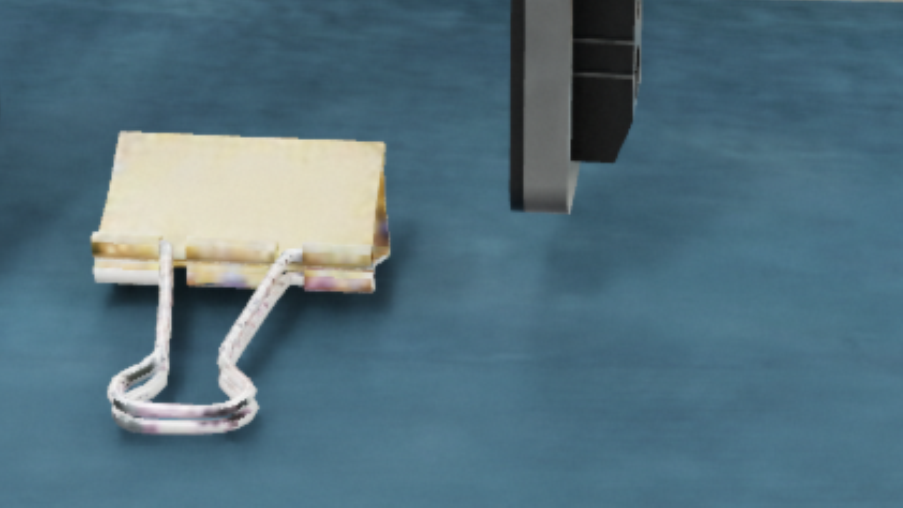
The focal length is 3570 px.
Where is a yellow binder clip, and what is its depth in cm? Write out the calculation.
Location: (294, 217)
Edges: (96, 282), (373, 282)
Size in the image = 373 − 96 = 277 px
Physical size ≈ 3.2 cm
Distance from the camera = focal length × physical size ÷ size in the image = 3570 × 3.2 ÷ 277 = 41.2 cm
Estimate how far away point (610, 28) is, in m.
0.40
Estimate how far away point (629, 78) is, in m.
0.40
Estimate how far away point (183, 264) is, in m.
0.41
